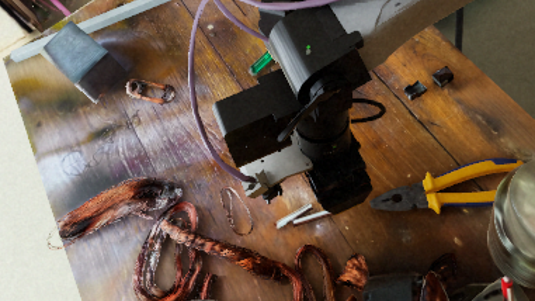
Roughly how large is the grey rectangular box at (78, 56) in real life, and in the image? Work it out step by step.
Real size ≈ 14.7 cm
Edges: (55, 35), (112, 87)
Size in pixels = sqrt((112 - 55)^2 + (87 - 35)^2) = 77 px
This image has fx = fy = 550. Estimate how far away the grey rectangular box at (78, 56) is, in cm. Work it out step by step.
Distance from the camera = focal length * real size / size in pixels = 550 * 14.7 / 77 = 105.0 cm
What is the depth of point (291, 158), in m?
0.595
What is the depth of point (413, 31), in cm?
46.9
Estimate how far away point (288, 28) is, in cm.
47.1
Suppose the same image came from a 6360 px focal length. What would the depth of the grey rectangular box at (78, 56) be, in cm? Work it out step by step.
Distance from the camera = focal length * real size / size in pixels = 6360 * 14.7 / 77 = 1214.2 cm
